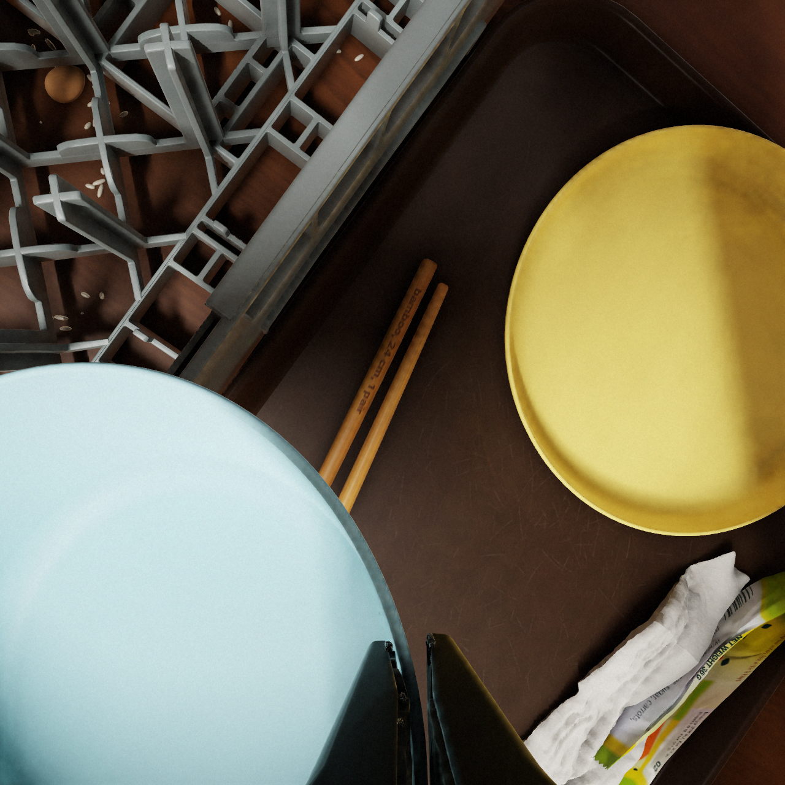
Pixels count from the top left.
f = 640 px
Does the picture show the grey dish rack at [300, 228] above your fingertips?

yes

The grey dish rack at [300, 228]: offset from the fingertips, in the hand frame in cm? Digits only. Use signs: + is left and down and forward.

2.4, -5.2, 11.8

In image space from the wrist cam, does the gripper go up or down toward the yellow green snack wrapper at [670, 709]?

down

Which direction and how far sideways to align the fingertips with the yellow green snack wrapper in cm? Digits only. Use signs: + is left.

-13.2

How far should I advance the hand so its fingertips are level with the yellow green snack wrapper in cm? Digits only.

14.8

